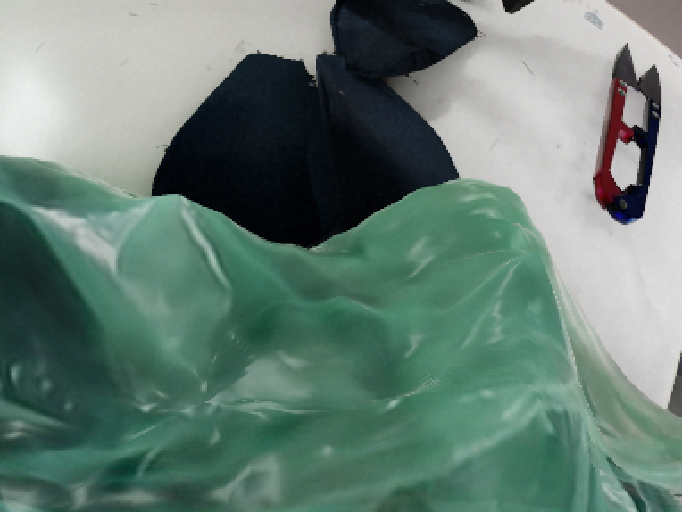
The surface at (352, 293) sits 71 mm from the camera.
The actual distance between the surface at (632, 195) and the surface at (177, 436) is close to 157 mm.
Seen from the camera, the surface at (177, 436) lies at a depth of 52 mm.
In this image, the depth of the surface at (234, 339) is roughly 62 mm.
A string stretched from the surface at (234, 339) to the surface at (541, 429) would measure 42 mm.
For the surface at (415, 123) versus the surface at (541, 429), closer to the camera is the surface at (541, 429).
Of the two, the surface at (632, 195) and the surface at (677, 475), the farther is the surface at (632, 195).
